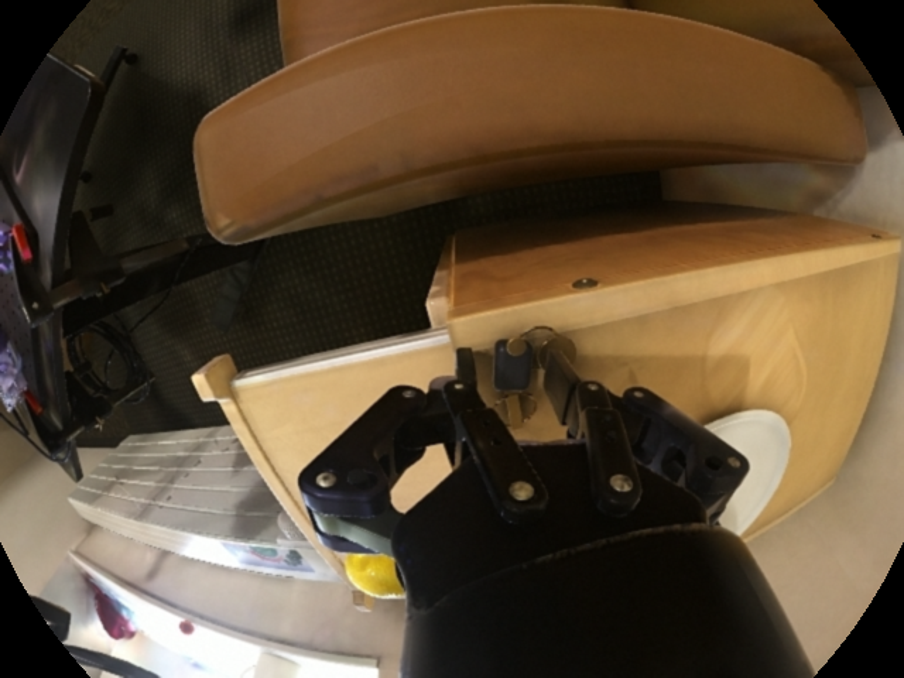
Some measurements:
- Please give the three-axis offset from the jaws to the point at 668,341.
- right 103 mm / up 8 mm / forward 13 mm
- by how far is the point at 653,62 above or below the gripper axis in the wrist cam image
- up 188 mm
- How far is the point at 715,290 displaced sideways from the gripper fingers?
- right 133 mm
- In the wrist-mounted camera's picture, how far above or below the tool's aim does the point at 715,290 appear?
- up 42 mm
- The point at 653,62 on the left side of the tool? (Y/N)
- N
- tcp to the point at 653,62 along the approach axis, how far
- 44 mm
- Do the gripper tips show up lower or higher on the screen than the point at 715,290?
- lower
